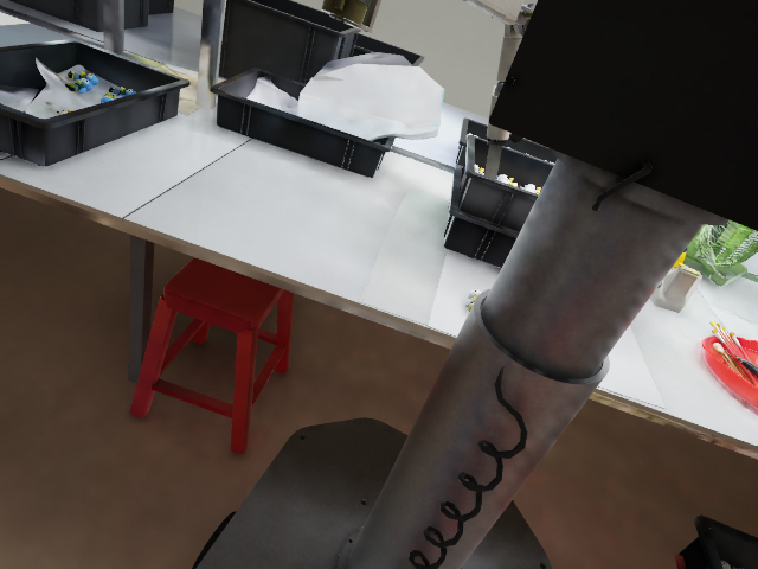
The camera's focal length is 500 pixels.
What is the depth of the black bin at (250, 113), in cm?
118.1
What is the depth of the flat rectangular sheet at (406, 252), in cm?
99.2
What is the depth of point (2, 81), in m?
1.027
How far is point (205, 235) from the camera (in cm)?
84.2
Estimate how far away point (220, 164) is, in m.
1.078
